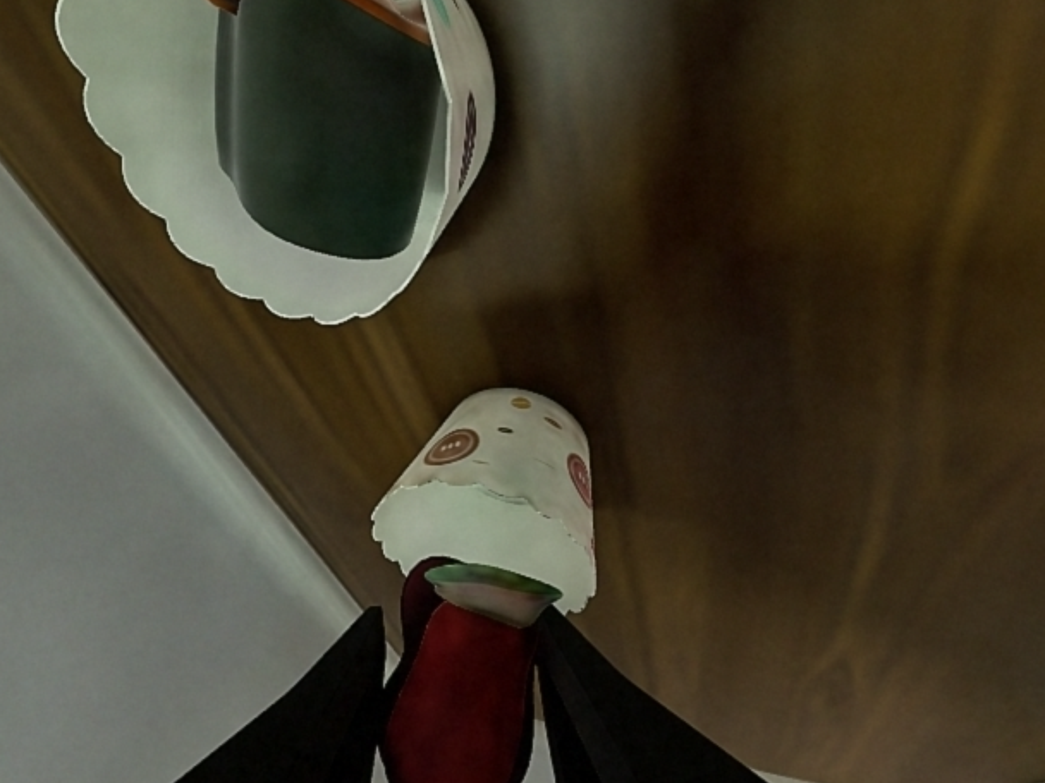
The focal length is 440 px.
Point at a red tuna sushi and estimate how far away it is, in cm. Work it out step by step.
Position in the image: (432, 703)
Opposite edges: (388, 677), (534, 705)
Size in pixels = sqrt((534 - 388)**2 + (705 - 677)**2) = 149 px
Actual size ~ 3.1 cm
Distance from the camera = focal length * actual size / size in pixels = 440 * 3.1 / 149 = 9.2 cm
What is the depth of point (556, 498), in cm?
10.4
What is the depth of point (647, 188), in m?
0.093
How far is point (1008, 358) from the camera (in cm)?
9.3
